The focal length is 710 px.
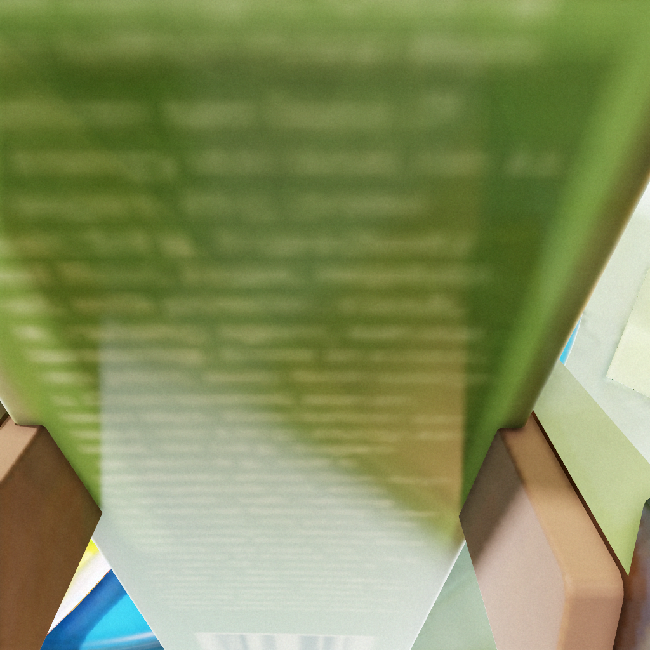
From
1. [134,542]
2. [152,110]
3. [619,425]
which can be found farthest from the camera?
[619,425]

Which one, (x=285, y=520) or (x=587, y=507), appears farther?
(x=285, y=520)

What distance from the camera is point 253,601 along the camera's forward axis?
9.1 centimetres

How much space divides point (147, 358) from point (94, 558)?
13.7 centimetres

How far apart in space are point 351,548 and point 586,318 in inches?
9.42

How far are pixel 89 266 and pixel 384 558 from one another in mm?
52

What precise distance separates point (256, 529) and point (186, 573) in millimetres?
17

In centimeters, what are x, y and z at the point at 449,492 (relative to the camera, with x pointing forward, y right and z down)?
(6.2, 1.1, 1.5)

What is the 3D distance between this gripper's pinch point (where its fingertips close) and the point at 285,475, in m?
0.025

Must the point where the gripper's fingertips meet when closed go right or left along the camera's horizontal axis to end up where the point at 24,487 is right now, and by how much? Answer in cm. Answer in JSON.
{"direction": "left", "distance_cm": 1.6}

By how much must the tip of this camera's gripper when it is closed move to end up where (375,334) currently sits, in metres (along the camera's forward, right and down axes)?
(-0.040, 0.007, -0.002)

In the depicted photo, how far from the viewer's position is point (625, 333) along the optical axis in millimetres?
283

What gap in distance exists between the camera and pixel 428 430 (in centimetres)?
5.2

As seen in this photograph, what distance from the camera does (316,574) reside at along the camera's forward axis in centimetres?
8.2

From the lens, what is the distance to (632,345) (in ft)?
0.917

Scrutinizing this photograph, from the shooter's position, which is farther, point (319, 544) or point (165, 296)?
point (319, 544)

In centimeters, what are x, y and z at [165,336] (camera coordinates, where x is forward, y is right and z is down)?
(4.3, -1.0, 0.1)

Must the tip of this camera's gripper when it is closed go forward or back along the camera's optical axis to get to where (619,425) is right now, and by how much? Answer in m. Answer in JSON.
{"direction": "forward", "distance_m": 0.178}

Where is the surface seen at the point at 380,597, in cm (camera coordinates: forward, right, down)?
(8.9, 0.7, 3.4)

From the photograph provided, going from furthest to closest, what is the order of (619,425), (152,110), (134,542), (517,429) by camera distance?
(619,425) > (134,542) > (517,429) > (152,110)

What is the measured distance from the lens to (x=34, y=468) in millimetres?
50

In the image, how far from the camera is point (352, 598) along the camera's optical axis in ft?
0.294

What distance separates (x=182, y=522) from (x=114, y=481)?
1.1cm

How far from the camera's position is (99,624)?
16.2 centimetres

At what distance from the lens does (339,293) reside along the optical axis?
0.039m

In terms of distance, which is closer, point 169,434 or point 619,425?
point 169,434
